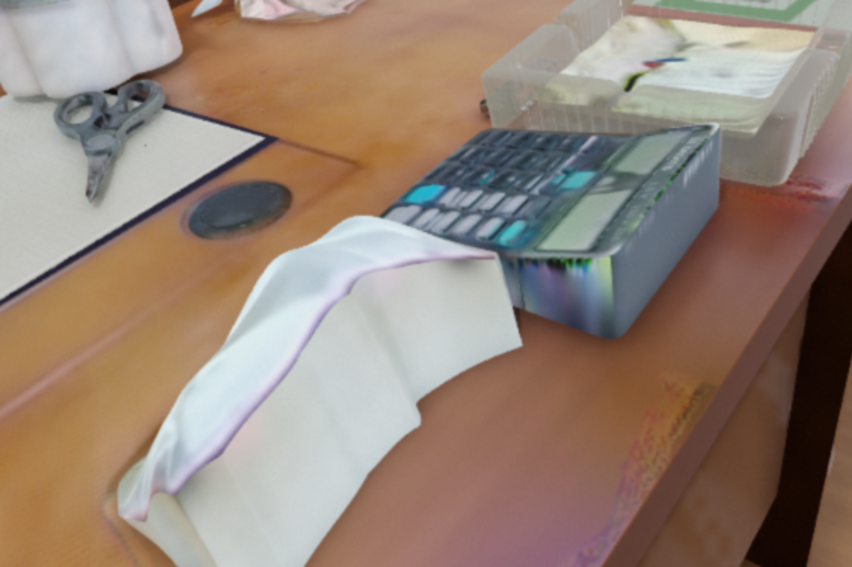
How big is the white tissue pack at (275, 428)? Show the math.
True size ≈ 15.9 cm
Endpoints: (161, 548), (455, 242)
Size in the image = √((455 - 161)² + (548 - 242)²) = 424 px
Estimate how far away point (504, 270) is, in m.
0.34
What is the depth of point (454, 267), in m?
0.32
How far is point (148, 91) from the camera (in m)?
0.63
